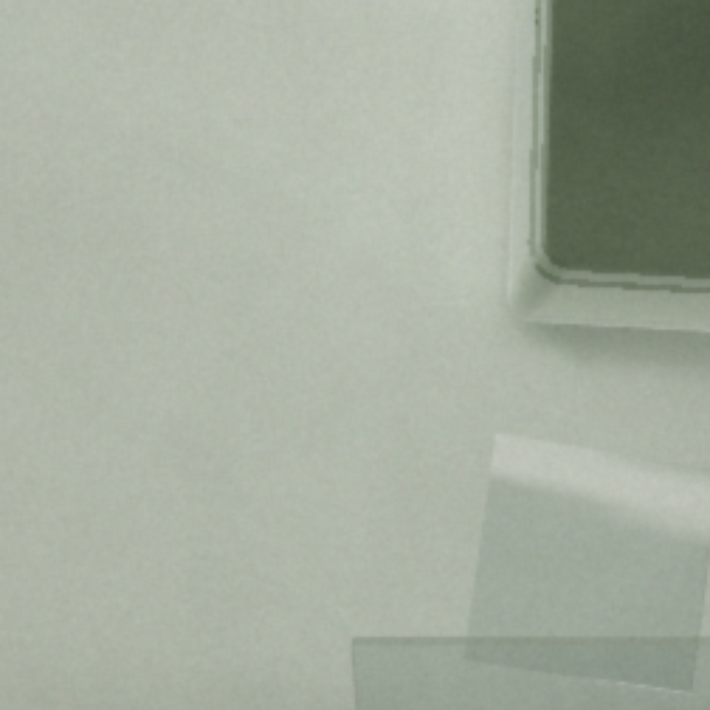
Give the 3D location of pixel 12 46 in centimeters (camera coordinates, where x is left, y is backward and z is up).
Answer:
(7.4, -21.1, 6.9)

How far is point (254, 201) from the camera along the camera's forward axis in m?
0.203

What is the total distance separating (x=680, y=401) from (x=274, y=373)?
90mm

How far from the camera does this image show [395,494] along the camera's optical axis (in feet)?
0.629

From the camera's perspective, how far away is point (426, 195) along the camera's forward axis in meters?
0.201

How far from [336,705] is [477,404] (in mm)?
68

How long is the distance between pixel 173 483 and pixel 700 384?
0.116 meters

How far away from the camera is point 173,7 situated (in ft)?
0.690

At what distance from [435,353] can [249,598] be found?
6.4cm

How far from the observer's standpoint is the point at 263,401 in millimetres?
196

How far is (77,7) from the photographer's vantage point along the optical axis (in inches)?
8.32

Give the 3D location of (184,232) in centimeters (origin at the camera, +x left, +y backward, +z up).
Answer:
(3.6, -20.2, 2.7)

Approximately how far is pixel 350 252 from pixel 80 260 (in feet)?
0.188

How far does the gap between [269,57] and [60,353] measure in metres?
0.080

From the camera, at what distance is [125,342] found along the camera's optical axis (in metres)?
0.200

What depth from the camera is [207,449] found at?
0.195m

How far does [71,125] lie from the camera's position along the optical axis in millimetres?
207

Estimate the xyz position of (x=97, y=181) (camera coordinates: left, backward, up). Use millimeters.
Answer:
(55, -205, 38)
